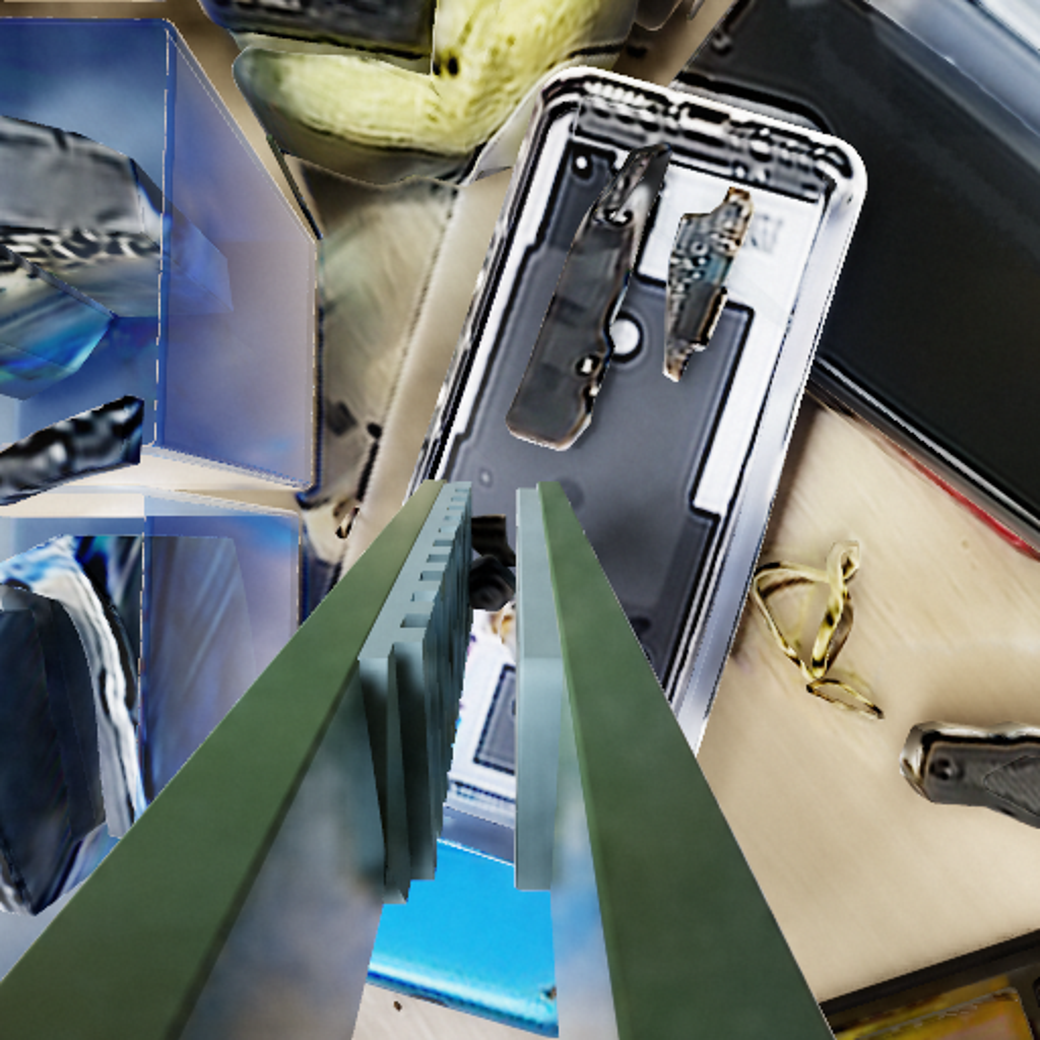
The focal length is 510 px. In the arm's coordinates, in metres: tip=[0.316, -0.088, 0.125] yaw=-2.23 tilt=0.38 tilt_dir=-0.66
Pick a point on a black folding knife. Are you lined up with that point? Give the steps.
Black folding knife: at (1012, 791)
Spot straight below the gripper: (498, 551)
Error right in the picture: about 0.124 m
Error up in the picture: about -0.056 m
Picture right, in the arm's axes = (cos(yaw), sin(yaw)) = (cos(-2.23), sin(-2.23)) = (-0.612, -0.790)
Picture up, in the arm's axes = (-sin(yaw), cos(yaw)) = (0.790, -0.612)
Move = error right * picture right + error up * picture up = 0.124 * (-0.612, -0.790) + (-0.056) * (0.790, -0.612) = (-0.120, -0.064) m
Target = tip + move = (0.316, -0.088) + (-0.120, -0.064) = (0.196, -0.152) m
Distance to move = sqrt((-0.120)^2 + (-0.064)^2) = 0.136 m
Lined up (within 0.02 m)? 0.136 >= 0.02, so no
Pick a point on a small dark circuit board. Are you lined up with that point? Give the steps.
Small dark circuit board: at (713, 234)
Spot straight below the gripper: (498, 551)
Error right in the picture: about 0.048 m
Error up in the picture: about 0.072 m
Picture right, in the arm's axes = (cos(yaw), sin(yaw)) = (cos(-2.23), sin(-2.23)) = (-0.612, -0.790)
Picture up, in the arm's axes = (-sin(yaw), cos(yaw)) = (0.790, -0.612)
Move = error right * picture right + error up * picture up = 0.048 * (-0.612, -0.790) + 0.072 * (0.790, -0.612) = (0.028, -0.082) m
Target = tip + move = (0.316, -0.088) + (0.028, -0.082) = (0.344, -0.170) m
Distance to move = sqrt(0.028^2 + (-0.082)^2) = 0.087 m
Lined up (within 0.02 m)? 0.087 >= 0.02, so no
